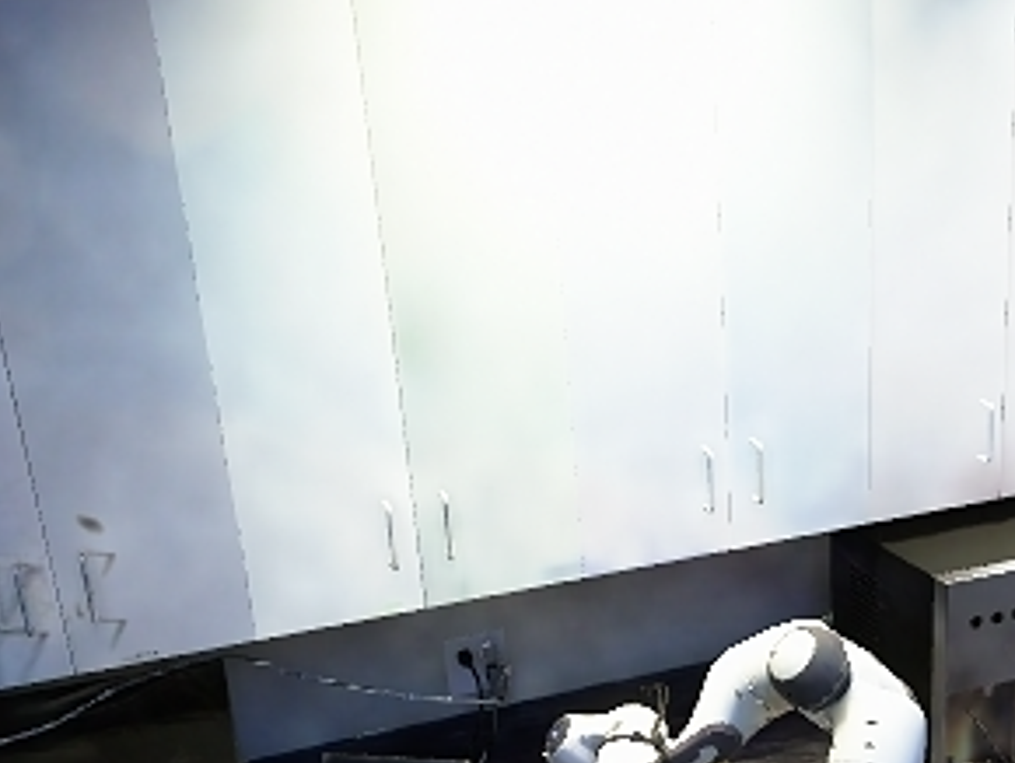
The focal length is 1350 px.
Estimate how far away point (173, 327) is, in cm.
186.4
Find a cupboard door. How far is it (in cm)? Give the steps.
Location: (491, 400)
Endpoints: (389, 291), (559, 271)
Size in the image = sqrt((559 - 389)^2 + (291 - 271)^2) = 171 px
Real size ≈ 25.7 cm
Distance from the camera = focal length * real size / size in the image = 1350 * 25.7 / 171 = 202.9 cm
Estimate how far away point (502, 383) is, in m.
2.043
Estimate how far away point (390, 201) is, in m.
1.907
